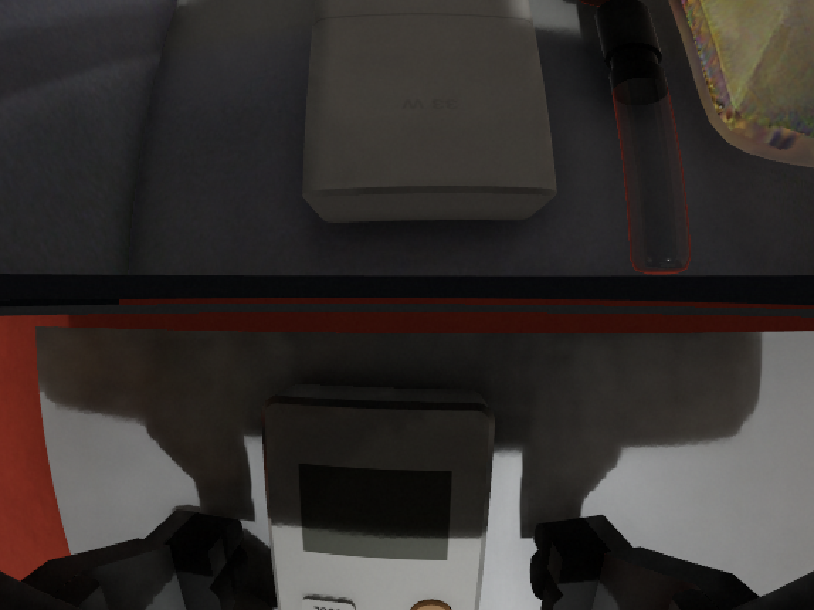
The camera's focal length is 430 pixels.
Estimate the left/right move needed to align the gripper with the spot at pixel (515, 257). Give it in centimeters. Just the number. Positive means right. 3.4
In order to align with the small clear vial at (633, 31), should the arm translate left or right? right
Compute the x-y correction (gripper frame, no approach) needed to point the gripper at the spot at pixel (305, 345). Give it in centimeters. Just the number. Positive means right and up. [-1.8, 4.4]
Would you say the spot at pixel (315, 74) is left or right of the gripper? left
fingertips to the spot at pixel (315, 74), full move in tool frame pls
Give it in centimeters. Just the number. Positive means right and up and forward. [-1.6, 10.4, 0.5]
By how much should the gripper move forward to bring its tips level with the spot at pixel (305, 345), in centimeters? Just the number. 1.1
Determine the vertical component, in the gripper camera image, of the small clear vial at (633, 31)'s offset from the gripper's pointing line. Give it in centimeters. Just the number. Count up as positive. 13.2
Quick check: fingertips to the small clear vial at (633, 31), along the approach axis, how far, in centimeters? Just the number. 1.5
